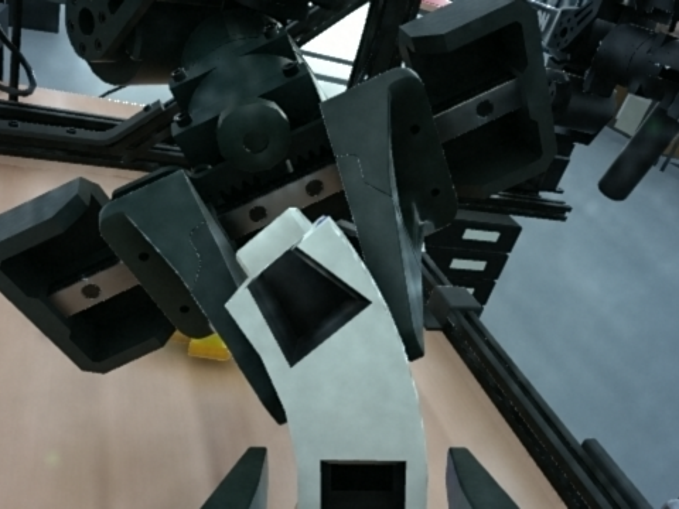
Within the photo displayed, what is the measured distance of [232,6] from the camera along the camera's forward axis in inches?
10.84

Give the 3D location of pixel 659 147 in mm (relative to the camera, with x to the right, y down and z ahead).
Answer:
(296, -99, 562)

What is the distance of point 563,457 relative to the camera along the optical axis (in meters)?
0.33

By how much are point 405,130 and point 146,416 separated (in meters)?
0.20

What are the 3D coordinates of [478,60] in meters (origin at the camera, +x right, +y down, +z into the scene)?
(0.045, -0.063, 0.198)

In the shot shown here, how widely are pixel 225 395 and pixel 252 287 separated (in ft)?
0.72

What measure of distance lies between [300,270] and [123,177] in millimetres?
423

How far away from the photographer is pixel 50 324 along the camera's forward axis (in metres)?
0.20

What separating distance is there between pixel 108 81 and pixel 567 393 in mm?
1901

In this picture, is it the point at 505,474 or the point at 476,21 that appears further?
the point at 505,474

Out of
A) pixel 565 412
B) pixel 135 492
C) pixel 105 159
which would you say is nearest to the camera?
pixel 135 492

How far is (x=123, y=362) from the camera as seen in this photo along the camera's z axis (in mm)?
213

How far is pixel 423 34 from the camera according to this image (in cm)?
17.6

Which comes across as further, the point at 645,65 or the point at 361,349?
the point at 645,65

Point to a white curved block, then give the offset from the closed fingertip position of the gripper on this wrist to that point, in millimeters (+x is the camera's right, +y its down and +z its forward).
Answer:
(378, 460), offset (4, -6, -13)

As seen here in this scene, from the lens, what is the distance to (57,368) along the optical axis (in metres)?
0.31

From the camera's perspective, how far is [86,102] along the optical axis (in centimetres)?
63.6

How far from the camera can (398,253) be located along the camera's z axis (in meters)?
0.14
